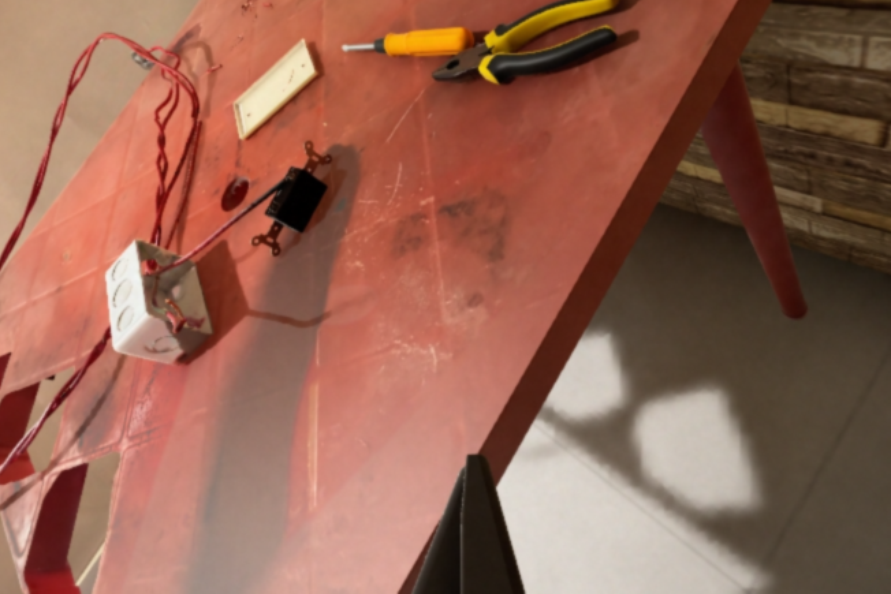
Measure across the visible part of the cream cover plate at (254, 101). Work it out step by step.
Physical size ≈ 11.7 cm
Edge pixels: (236, 124), (312, 56)
Size in the image = √((312 - 236)² + (124 - 56)²) = 102 px
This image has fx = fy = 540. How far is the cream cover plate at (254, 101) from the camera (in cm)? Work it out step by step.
Depth = focal length · physical size / size in the image = 540 · 11.7 / 102 = 61.9 cm
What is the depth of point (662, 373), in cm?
101.2
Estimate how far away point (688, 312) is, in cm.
103.2
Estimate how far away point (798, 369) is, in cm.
90.6
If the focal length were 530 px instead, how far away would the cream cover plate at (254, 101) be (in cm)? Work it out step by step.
Depth = focal length · physical size / size in the image = 530 · 11.7 / 102 = 60.8 cm
